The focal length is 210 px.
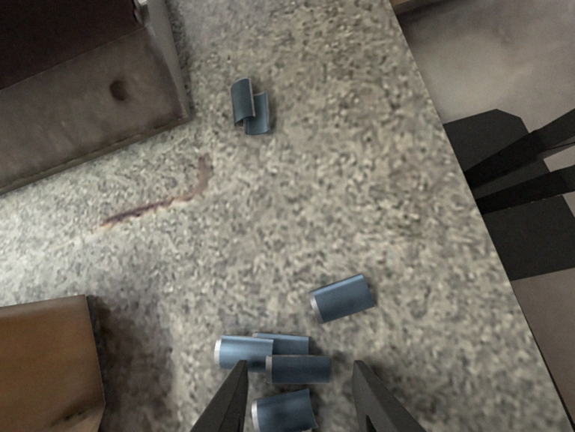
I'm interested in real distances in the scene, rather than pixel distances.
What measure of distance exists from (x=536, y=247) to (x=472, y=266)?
3.250 feet

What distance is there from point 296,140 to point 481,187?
38.19 inches

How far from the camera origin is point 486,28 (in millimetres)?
1134

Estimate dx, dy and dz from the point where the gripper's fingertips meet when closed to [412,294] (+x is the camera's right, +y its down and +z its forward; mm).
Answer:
(46, -28, 4)

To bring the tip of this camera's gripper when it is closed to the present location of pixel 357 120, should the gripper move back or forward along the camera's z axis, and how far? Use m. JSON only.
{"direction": "forward", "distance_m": 0.022}

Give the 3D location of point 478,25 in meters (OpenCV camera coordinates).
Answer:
(1.018, -1.014, 1.143)

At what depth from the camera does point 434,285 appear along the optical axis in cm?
8.7

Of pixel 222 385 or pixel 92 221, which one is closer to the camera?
pixel 222 385

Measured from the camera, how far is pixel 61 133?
0.117 m

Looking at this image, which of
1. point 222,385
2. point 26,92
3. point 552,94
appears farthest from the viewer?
point 552,94

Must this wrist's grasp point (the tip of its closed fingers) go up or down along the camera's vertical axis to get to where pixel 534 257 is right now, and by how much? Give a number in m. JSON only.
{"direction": "down", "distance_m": 0.078}

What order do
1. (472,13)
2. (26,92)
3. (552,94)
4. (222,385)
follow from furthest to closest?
(472,13), (552,94), (26,92), (222,385)

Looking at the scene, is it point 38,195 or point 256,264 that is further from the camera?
point 38,195

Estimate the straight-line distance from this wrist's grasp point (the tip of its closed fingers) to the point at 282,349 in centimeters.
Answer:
1.0

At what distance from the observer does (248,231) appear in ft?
0.336

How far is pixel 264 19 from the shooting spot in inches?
4.90

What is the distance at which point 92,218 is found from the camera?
11.7 centimetres

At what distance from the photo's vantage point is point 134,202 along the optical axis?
0.377 ft

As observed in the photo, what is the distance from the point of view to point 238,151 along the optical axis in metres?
0.111

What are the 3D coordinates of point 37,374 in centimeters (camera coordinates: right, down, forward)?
(-9.3, 5.9, 8.0)

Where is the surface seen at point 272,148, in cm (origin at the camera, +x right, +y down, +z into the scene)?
(-0.8, -3.4, 10.9)

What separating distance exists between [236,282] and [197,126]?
8.6 centimetres

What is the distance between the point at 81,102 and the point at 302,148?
120mm

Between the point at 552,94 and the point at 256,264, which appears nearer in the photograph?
the point at 256,264

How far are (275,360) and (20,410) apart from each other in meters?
0.087

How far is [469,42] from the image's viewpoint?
1134 millimetres

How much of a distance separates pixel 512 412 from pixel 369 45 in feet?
0.542
